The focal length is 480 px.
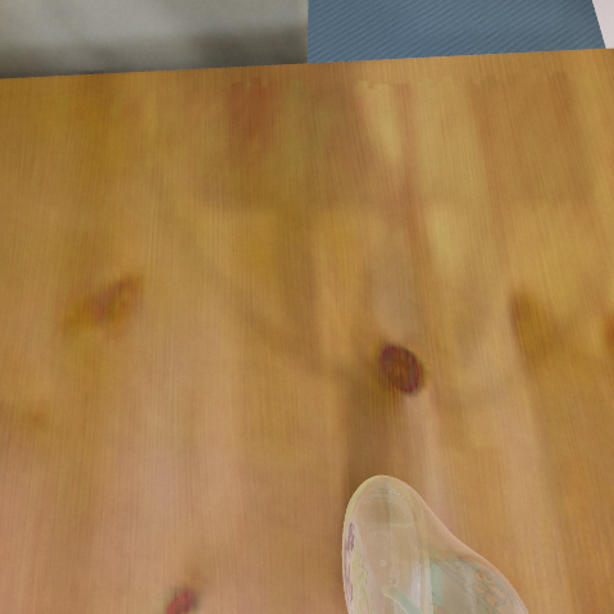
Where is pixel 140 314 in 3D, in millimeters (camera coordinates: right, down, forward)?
(-88, 4, 249)

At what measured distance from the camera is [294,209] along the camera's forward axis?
26.6 cm

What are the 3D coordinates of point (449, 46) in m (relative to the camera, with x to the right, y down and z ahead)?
(0.359, -0.657, 1.199)

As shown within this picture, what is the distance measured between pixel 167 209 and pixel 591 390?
242 millimetres

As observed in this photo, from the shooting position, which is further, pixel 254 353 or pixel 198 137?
pixel 198 137

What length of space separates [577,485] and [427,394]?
0.264 feet

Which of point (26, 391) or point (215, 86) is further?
point (215, 86)

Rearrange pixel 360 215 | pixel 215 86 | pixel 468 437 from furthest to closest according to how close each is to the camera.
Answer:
pixel 215 86 > pixel 360 215 > pixel 468 437

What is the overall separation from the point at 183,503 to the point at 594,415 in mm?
204

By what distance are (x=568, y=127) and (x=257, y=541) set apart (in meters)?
0.284

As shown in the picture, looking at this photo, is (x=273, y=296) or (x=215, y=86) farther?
(x=215, y=86)

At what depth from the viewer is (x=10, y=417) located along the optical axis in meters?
0.235

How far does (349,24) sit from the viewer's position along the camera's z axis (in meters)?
1.214

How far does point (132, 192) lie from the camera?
268 mm

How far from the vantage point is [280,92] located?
0.938 ft

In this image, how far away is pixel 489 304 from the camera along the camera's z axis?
0.253 metres

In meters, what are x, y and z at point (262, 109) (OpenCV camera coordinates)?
(-0.027, -0.118, 0.283)

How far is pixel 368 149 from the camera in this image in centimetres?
27.6

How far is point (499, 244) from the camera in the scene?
0.859 feet

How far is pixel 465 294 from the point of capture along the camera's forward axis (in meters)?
0.254

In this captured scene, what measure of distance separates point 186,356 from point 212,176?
4.10 inches

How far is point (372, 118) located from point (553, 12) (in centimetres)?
129.6

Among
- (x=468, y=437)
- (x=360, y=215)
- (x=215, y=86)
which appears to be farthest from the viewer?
(x=215, y=86)
